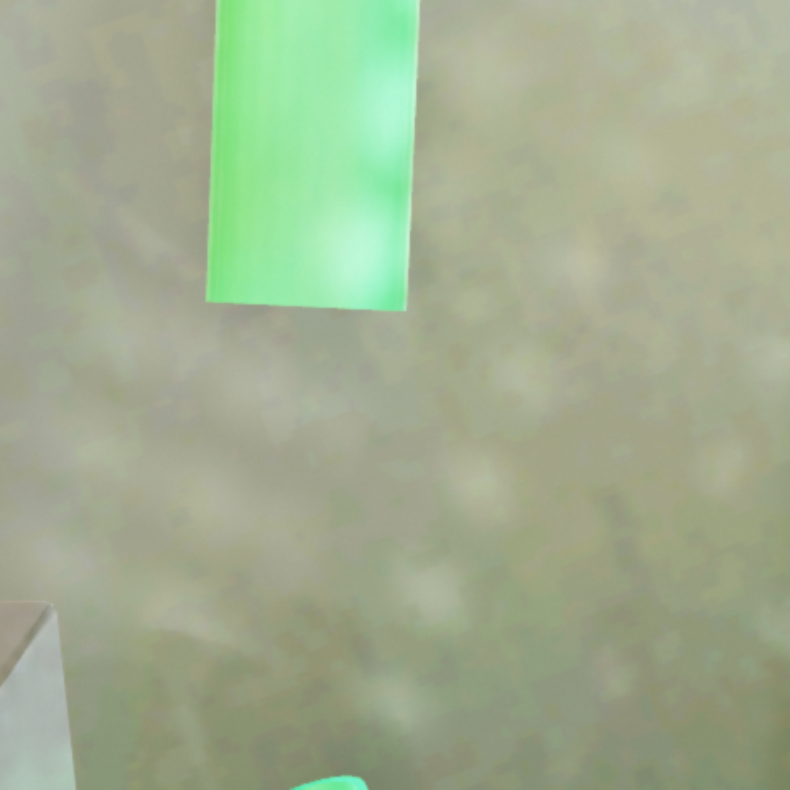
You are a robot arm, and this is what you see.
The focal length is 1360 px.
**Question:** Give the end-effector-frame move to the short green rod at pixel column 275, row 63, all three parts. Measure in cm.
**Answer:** left by 3.0; up by 3.8; forward by 11.5

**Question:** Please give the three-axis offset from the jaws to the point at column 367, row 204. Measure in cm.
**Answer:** left by 1.7; up by 1.8; forward by 11.4

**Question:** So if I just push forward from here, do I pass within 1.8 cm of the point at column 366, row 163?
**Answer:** No

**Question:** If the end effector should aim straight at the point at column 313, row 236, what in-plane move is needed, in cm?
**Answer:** left by 2.5; up by 1.5

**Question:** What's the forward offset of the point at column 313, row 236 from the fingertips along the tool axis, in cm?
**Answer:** 10.9

